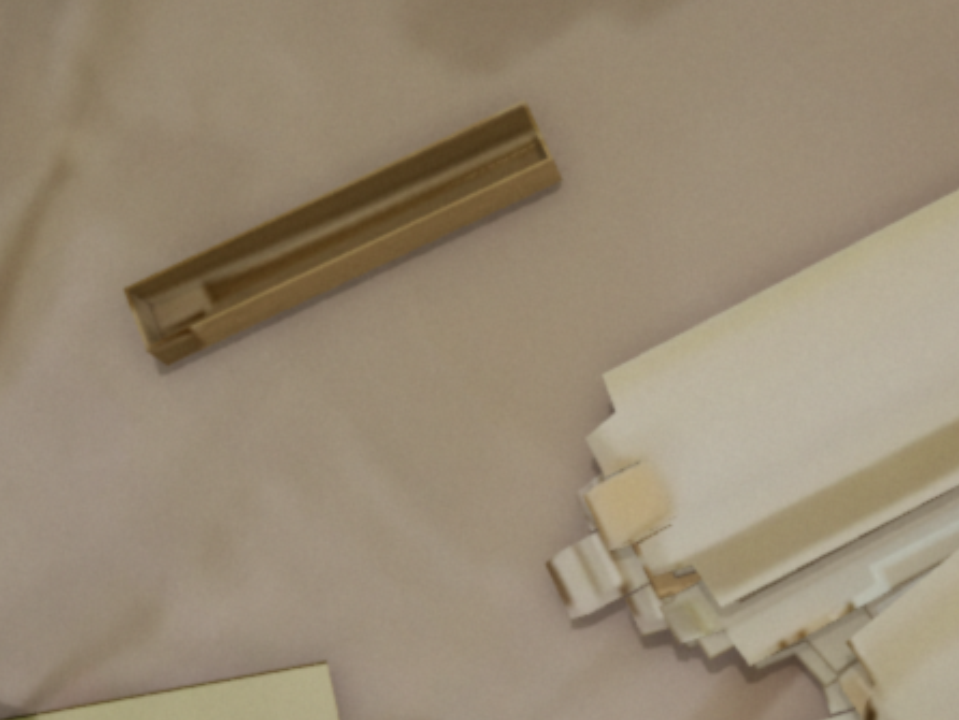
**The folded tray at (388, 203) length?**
~14 cm

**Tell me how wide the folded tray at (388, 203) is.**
~3 cm

